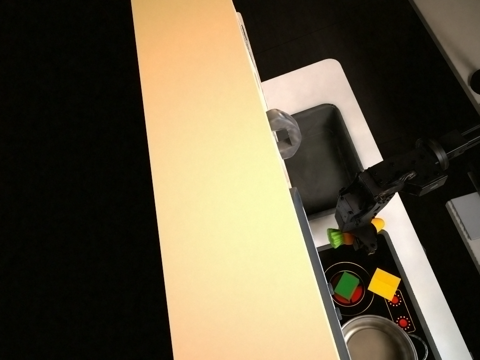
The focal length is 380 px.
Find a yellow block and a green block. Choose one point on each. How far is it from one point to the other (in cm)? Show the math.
Yellow block: at (381, 283), depth: about 61.8 cm
Green block: at (347, 288), depth: about 63.0 cm
Difference across the image: about 5.3 cm
Depth difference = 63.0 - 61.8 = 1.2 cm
Total distance = sqrt(difference across the image^2 + depth difference^2) = sqrt(5.3^2 + 1.2^2) = 5.4 cm
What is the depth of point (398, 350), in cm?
60.7
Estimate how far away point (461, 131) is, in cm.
45.1
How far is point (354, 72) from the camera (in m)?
1.485
